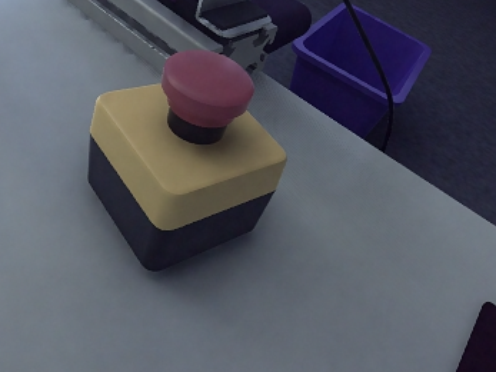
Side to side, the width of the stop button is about 89 millimetres.
